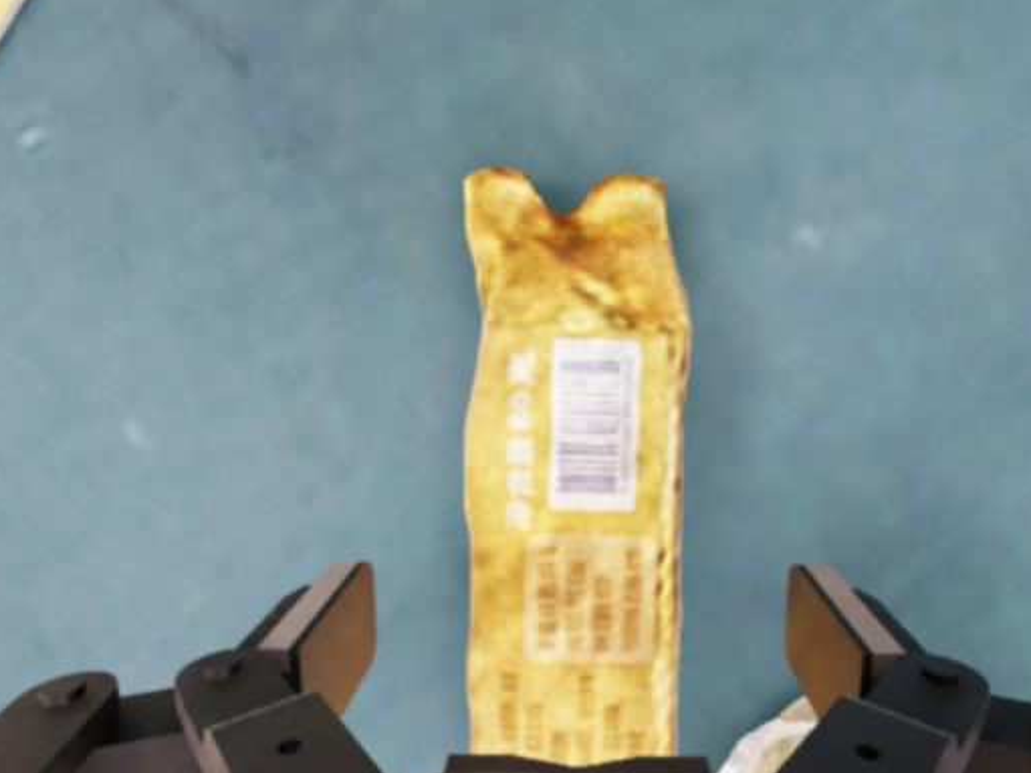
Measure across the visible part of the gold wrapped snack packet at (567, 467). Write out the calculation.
Physical size ≈ 4.9 cm
Opposite edges: (464, 467), (681, 467)
Size in pixels = 681 - 464 = 217 px
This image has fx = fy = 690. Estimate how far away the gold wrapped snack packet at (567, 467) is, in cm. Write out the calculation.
Depth = focal length · physical size / size in pixels = 690 · 4.9 / 217 = 15.6 cm
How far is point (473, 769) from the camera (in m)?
0.081
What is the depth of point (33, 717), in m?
0.087
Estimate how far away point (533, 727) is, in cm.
16.1
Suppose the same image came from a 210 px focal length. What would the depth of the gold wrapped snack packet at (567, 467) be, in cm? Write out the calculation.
Depth = focal length · physical size / size in pixels = 210 · 4.9 / 217 = 4.7 cm
